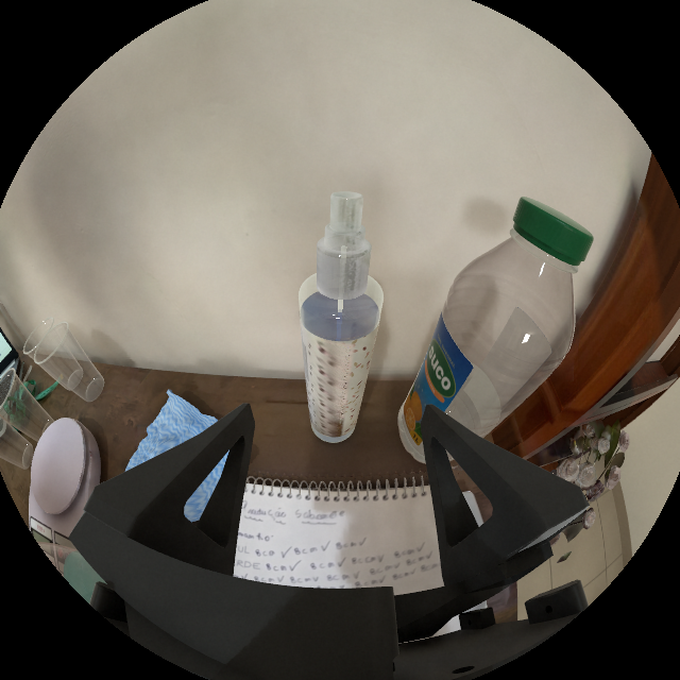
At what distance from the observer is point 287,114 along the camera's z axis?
0.113m

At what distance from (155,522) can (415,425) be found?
0.633 feet

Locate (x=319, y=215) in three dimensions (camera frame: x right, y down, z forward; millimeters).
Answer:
(-15, -92, 169)

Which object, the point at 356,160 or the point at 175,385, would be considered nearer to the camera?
the point at 356,160

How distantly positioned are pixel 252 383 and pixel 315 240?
0.606 feet

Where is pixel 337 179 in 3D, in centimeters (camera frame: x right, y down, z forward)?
(-0.2, -11.1, 14.9)

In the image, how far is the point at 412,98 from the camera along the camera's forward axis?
0.102 meters

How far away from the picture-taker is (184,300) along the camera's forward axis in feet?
0.740

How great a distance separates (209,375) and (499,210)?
0.357 m

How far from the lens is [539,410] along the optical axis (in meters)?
0.313

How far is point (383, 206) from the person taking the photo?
164 mm

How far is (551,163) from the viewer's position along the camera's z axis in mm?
113

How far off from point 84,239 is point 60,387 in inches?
12.10

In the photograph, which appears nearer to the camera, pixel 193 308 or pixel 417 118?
pixel 417 118

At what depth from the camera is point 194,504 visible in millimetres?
171

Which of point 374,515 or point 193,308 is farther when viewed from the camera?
point 193,308

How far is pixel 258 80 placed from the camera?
0.092 metres
